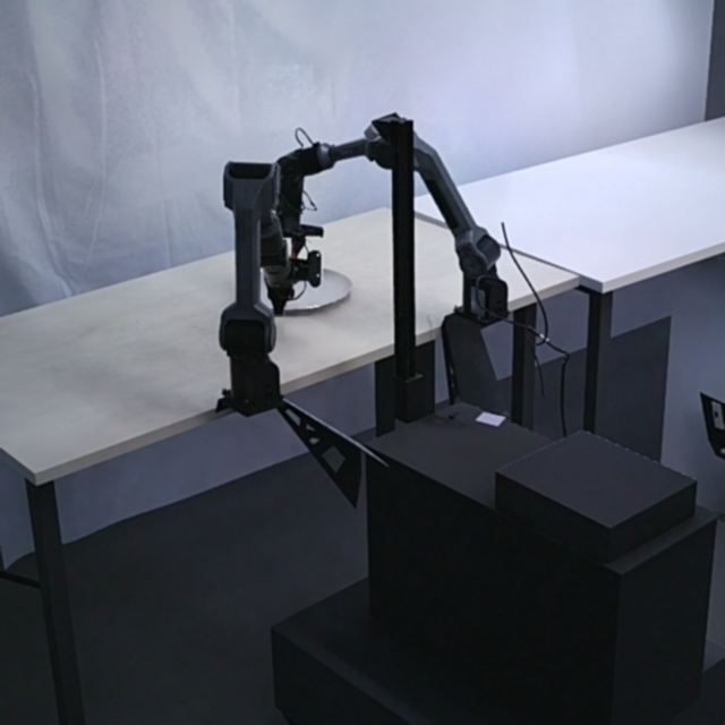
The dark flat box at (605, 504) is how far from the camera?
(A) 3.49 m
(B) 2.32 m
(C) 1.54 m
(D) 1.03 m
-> (B) 2.32 m
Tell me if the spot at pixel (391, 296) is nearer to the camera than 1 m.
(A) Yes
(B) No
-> (B) No
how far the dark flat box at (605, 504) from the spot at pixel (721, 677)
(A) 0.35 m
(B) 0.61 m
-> (B) 0.61 m
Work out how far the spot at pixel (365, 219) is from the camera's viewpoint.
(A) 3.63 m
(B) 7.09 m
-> (A) 3.63 m
